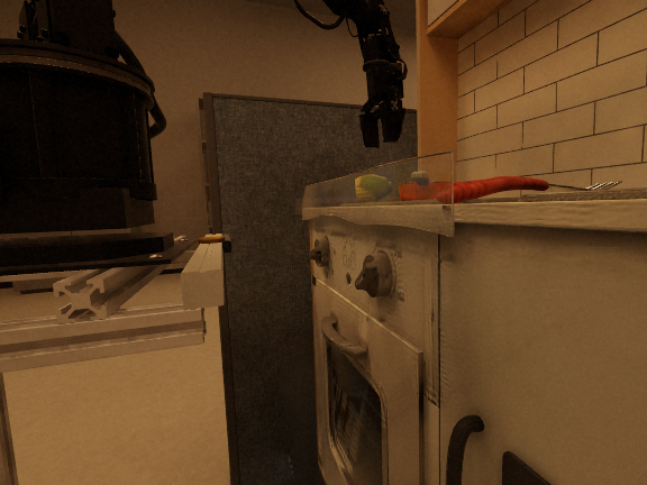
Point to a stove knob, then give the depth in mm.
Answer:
(374, 265), 291 mm

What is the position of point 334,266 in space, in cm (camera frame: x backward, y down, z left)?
(-45.1, 3.3, -1.7)

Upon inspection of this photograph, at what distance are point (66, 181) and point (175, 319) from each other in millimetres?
107

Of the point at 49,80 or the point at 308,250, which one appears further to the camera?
the point at 308,250

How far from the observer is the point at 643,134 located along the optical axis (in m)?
0.317

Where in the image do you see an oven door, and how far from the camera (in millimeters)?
(354, 438), 420 millimeters

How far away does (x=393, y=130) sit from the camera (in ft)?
1.517

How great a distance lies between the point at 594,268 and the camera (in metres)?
0.124

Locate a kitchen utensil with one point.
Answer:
[474, 190]

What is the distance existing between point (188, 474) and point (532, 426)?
1019mm

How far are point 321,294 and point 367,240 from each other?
18.8 centimetres

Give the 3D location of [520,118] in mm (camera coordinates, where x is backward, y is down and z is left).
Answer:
(-459, -176, -282)

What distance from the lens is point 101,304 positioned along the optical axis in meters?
0.183

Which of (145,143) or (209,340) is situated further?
(209,340)

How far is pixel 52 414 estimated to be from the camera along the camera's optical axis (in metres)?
1.245

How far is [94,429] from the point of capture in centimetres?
114.2

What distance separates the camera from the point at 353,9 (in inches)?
17.49

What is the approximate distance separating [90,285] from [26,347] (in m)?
0.037

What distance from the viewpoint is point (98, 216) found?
216 millimetres

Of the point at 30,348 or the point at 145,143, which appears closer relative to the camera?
the point at 30,348
